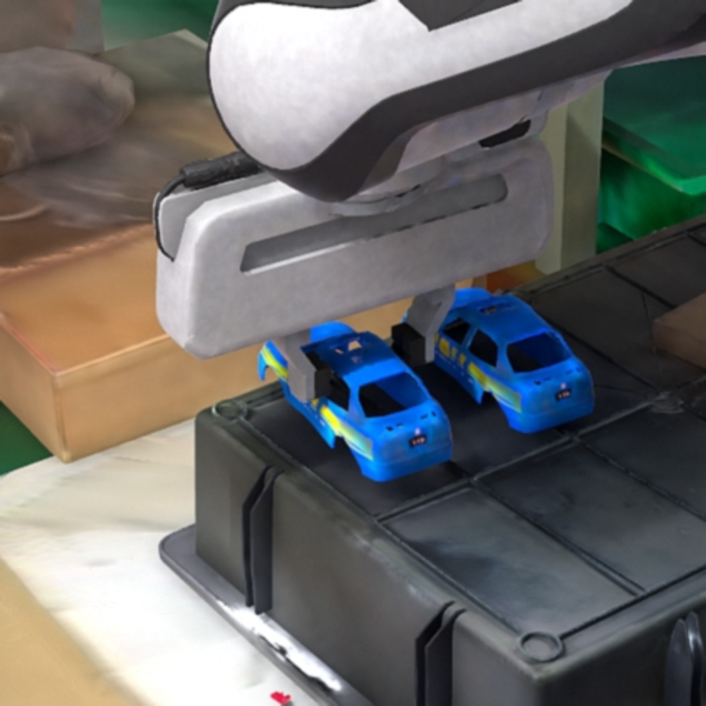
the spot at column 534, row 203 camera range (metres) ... 1.004
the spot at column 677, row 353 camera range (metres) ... 1.118
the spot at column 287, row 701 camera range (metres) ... 1.020
